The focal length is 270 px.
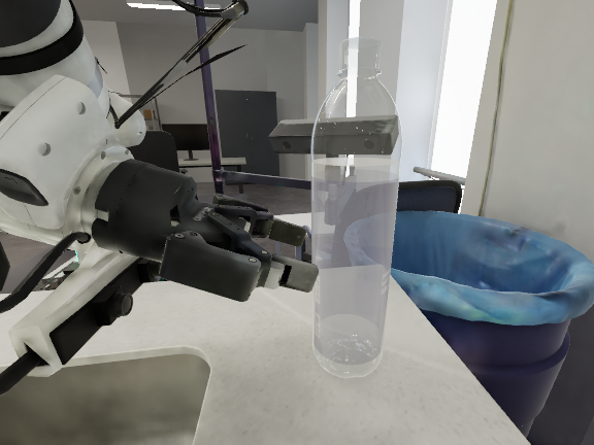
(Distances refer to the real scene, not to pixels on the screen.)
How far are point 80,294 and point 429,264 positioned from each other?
0.922 m

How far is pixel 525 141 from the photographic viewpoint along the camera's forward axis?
2.597ft

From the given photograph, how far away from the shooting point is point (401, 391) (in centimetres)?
23.8

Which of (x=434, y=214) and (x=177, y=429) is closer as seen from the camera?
(x=177, y=429)

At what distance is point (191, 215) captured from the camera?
8.66 inches

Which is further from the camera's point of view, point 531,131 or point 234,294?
point 531,131

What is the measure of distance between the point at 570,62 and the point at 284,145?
844 millimetres

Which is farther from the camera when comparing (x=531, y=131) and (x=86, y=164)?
(x=531, y=131)

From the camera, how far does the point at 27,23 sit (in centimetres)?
17.5

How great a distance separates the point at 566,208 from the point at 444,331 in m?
0.558

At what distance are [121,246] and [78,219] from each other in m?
0.031

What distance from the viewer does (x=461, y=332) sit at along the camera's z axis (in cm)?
46.6

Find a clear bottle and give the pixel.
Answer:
(368, 197)

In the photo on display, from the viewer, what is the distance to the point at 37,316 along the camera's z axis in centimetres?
18.1

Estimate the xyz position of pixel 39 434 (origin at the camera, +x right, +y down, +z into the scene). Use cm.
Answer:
(-29.5, 24.6, 33.6)

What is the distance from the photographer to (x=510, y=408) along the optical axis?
0.490 m

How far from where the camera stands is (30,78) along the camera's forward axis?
0.201 metres

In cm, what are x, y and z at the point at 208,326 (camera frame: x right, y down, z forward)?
(-10.5, 12.7, 33.8)
